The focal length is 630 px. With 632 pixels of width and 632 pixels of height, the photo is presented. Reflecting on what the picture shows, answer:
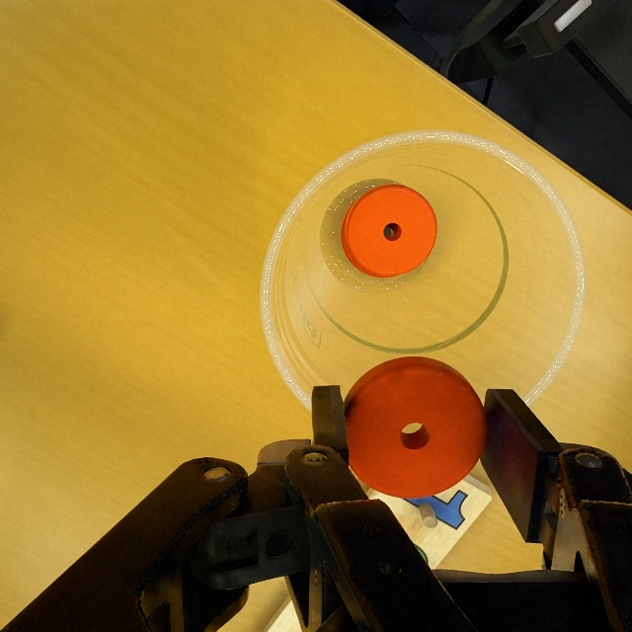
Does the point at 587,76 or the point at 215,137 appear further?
the point at 587,76

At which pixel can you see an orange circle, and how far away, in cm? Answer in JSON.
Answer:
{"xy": [381, 465], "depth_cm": 16.3}

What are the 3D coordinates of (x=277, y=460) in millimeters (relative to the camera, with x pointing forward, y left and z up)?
(131, 8, -30)

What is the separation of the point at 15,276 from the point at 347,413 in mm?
195

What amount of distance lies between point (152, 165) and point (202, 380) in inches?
4.02

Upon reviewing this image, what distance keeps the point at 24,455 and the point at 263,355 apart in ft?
0.425

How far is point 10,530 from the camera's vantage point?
1.064 ft

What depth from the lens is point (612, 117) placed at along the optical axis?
48.84 inches

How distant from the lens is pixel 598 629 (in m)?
0.083

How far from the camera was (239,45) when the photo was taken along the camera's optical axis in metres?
0.259

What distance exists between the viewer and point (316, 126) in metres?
0.270

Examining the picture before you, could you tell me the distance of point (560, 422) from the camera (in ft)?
1.035

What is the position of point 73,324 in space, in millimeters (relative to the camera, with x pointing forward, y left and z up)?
(292, 112, -4)

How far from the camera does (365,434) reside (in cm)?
16.1

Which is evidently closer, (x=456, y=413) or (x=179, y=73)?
(x=456, y=413)

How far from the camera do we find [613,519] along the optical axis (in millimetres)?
96

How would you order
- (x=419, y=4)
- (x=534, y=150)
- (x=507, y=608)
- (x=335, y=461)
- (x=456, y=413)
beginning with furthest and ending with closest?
(x=419, y=4), (x=534, y=150), (x=456, y=413), (x=335, y=461), (x=507, y=608)

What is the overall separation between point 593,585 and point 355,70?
226 millimetres
